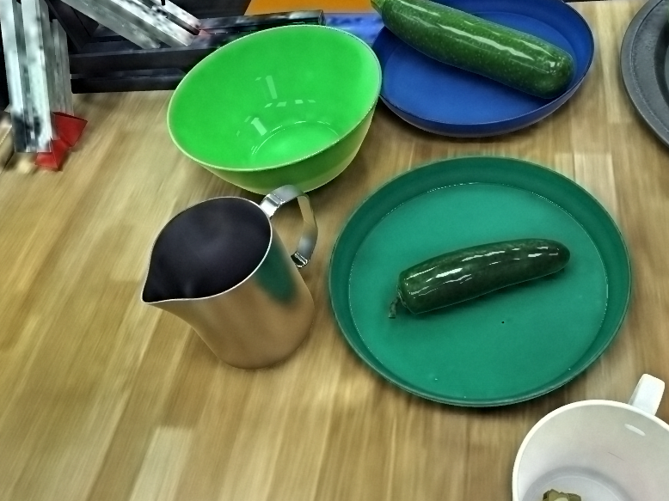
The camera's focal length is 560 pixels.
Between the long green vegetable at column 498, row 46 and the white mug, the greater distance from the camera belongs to the long green vegetable.
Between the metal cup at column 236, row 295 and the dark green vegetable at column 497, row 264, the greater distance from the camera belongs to the dark green vegetable.
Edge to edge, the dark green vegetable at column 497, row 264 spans 3 cm.
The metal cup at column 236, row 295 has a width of 9 cm.
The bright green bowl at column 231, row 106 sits 46 cm from the camera.
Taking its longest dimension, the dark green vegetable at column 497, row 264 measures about 11 cm.
